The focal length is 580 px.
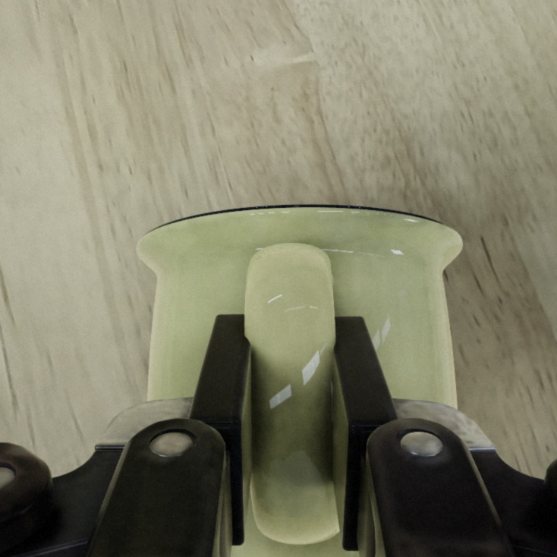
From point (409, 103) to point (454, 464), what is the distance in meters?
0.207

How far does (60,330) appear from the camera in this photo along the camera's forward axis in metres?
0.225

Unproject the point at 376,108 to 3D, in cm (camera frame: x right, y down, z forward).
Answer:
(4.1, -7.1, 24.3)

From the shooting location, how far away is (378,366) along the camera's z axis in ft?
0.294

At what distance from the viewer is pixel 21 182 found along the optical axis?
0.239m

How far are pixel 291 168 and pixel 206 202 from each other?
37 millimetres

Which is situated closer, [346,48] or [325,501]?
[325,501]

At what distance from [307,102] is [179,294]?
131mm

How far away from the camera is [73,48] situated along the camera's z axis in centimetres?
25.3

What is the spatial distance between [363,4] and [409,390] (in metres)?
0.191

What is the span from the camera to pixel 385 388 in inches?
3.28

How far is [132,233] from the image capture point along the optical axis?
0.765 feet

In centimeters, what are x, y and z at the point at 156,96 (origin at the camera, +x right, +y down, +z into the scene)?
(-5.2, -7.8, 24.7)

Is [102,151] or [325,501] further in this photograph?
[102,151]

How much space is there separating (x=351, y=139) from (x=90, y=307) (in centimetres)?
12.5

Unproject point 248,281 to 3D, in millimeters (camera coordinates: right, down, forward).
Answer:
(-5, 0, 104)

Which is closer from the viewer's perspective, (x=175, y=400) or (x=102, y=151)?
(x=175, y=400)

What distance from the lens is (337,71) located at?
0.812ft

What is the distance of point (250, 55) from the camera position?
0.821 feet

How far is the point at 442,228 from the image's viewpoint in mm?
145

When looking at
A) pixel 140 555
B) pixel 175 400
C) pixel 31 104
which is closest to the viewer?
pixel 140 555

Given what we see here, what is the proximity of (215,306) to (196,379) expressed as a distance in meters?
0.018

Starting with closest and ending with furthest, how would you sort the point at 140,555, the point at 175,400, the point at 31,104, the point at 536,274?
the point at 140,555
the point at 175,400
the point at 536,274
the point at 31,104
